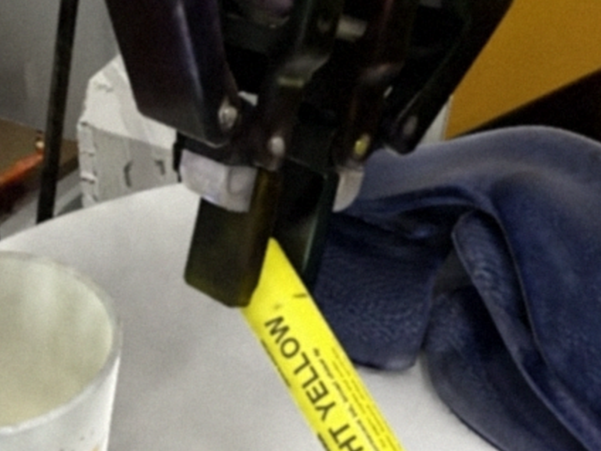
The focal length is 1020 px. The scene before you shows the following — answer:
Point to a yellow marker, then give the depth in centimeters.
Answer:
[335,385], 25.0 centimeters

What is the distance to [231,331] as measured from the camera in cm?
47.4

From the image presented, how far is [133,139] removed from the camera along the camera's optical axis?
1.49 meters

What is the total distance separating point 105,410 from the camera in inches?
12.75

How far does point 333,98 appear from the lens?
0.27m

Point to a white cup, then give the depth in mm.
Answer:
(9, 399), 386 mm

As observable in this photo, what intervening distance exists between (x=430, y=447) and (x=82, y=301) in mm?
161

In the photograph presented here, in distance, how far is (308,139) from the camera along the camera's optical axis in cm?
27.5

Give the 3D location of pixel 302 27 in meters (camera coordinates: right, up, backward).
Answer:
(0.000, 0.045, -0.238)

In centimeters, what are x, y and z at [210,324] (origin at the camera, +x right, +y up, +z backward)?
(-4.2, -4.6, -47.7)

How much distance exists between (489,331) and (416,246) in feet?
0.19

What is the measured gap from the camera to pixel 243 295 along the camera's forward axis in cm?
26.1

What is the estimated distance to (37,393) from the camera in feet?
1.26

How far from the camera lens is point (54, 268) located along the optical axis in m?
0.35
